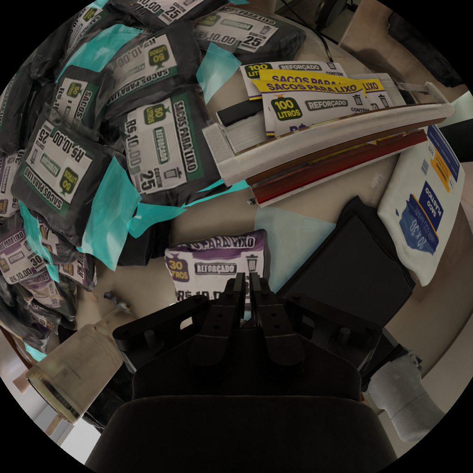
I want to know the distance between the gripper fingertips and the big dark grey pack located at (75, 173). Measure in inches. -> ~10.5 in
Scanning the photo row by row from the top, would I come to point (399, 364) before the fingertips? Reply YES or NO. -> NO
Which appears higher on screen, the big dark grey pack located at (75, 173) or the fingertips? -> the big dark grey pack located at (75, 173)
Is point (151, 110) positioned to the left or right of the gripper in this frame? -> left
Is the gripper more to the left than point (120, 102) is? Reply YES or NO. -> NO
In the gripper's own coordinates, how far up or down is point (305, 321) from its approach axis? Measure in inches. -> down: 4.8 in
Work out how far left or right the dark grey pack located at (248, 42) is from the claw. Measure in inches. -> right: 0.2 in
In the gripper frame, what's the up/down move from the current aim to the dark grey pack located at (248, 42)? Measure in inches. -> up: 12.7 in
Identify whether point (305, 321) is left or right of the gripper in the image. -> right
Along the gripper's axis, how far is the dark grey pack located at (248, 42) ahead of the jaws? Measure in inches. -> ~3.5 in
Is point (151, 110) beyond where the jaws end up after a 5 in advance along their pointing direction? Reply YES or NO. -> NO
